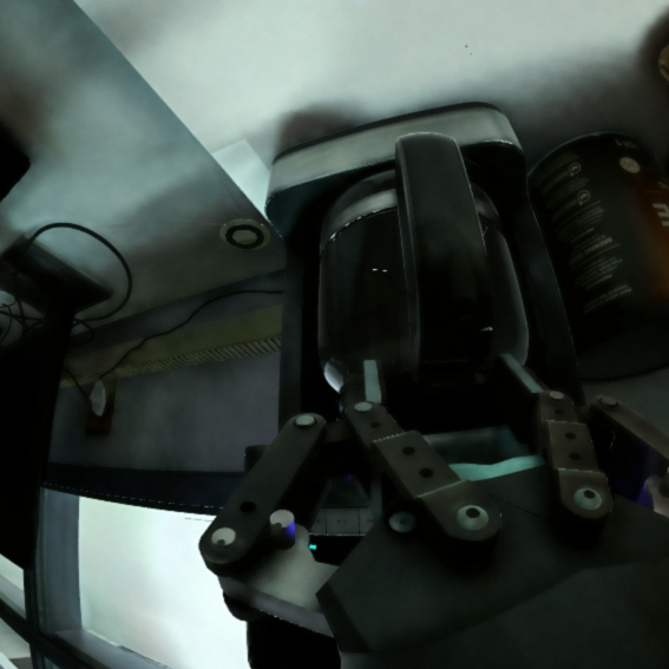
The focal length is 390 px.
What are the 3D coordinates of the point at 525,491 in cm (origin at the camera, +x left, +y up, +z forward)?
(-4.4, -3.6, 7.8)

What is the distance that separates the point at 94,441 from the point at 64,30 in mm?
825

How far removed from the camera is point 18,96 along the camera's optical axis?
0.979 ft

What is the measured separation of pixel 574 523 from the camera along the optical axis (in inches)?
2.35

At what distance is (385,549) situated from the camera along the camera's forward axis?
69mm

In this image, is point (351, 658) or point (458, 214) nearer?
point (351, 658)

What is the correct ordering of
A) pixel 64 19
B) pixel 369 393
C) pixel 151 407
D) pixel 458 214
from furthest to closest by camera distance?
pixel 151 407 → pixel 64 19 → pixel 458 214 → pixel 369 393

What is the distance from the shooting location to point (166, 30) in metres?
0.184

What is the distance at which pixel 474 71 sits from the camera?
0.217 meters

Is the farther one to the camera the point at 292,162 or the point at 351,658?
the point at 292,162

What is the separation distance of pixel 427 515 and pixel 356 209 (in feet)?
0.699

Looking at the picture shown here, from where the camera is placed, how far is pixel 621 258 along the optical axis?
0.212 metres

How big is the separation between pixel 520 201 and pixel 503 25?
0.431ft

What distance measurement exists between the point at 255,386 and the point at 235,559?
604mm

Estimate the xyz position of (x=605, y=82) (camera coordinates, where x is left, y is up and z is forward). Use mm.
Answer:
(-200, 192, 200)

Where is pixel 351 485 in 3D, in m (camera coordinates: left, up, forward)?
(-0.007, -0.069, 0.171)

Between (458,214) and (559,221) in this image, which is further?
(559,221)

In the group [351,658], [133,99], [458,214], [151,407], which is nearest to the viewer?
[351,658]

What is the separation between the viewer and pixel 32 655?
1.999 feet

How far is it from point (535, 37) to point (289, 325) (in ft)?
0.900

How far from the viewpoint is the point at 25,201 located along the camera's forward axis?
1.510ft

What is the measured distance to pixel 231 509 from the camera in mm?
80

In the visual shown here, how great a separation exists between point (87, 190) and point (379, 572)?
0.604m
